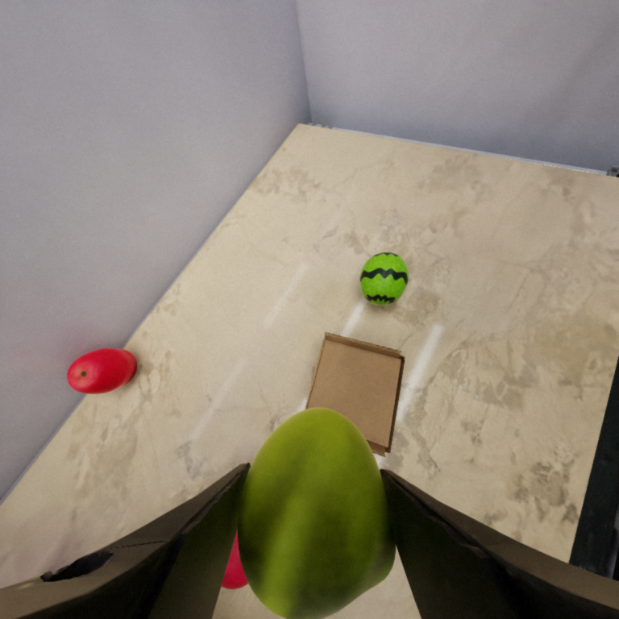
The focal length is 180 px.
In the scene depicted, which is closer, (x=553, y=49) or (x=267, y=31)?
(x=553, y=49)

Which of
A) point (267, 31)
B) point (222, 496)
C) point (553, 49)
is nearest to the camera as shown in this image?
point (222, 496)

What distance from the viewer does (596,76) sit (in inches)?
11.04

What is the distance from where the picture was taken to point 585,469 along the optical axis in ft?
0.704

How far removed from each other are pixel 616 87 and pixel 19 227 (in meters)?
0.859

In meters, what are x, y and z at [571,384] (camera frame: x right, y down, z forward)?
(0.342, 0.097, 0.240)

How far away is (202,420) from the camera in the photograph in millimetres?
309

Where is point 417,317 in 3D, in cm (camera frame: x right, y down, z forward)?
(17.6, 1.2, 29.8)

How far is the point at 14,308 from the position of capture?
0.249 metres

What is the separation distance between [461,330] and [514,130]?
43.5cm

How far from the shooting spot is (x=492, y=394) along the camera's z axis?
0.251 metres

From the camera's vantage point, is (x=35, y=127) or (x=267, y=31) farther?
(x=267, y=31)

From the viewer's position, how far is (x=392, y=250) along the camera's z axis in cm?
34.2

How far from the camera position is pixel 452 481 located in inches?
9.11

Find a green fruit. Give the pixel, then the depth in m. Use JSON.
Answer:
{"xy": [316, 489], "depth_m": 0.067}

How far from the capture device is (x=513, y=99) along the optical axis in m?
0.335

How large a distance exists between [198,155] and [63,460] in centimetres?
61.1

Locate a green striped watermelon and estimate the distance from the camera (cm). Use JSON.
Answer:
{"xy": [380, 280], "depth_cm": 26.0}

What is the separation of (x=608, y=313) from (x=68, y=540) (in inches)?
34.43
